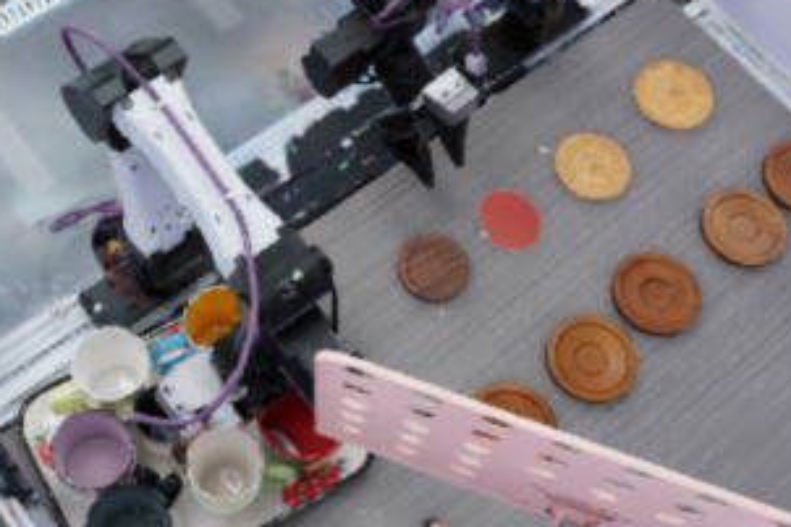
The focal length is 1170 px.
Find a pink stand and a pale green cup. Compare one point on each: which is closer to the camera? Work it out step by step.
Pink stand: pixel (370, 415), depth ≈ 79.7 cm
Pale green cup: pixel (124, 360), depth ≈ 134.7 cm
Compare the depths: 79.7 < 134.7
Closer: pink stand
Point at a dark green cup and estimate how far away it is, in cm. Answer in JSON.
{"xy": [145, 525], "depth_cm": 128.7}
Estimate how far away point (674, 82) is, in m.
1.593
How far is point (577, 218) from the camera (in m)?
1.499
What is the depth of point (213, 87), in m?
1.555
